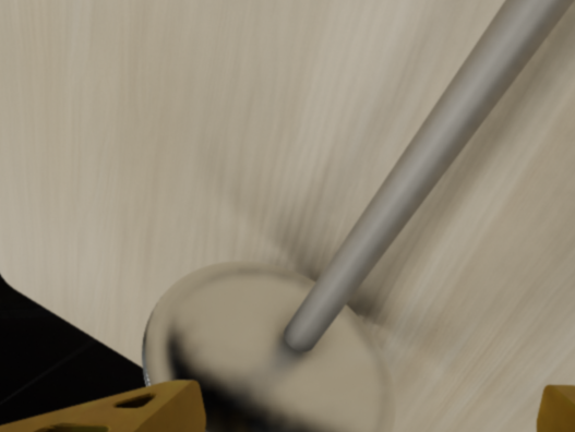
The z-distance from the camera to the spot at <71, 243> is 16.8 inches.
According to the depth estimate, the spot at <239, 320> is 9.1 inches from the camera.
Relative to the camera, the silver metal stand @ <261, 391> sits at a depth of 8.1 inches.
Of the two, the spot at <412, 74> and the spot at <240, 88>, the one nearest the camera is the spot at <412, 74>.
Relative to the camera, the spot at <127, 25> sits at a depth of 12.2 inches.
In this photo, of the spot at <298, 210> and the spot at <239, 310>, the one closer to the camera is the spot at <239, 310>.
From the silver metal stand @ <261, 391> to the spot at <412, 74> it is 7.1 inches.
